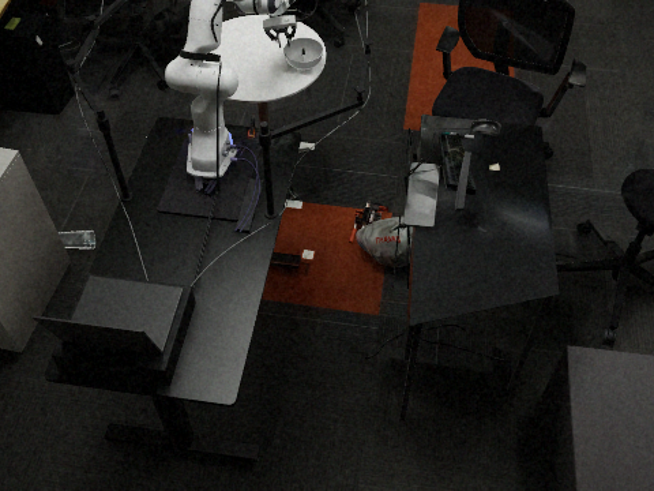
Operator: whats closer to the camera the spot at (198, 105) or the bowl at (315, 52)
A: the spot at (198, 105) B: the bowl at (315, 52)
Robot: A
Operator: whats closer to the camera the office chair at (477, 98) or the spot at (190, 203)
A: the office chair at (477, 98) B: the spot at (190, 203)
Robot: B
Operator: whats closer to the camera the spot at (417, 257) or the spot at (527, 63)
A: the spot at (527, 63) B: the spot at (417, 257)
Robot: B
